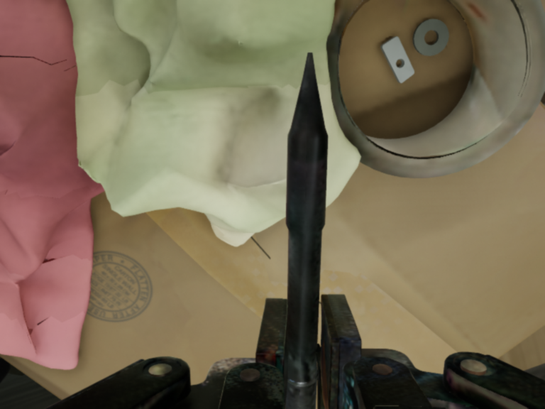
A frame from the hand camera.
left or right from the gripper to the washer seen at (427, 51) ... Right
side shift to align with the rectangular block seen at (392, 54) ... Right by 5 cm
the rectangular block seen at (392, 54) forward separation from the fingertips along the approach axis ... 12 cm
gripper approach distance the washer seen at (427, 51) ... 13 cm
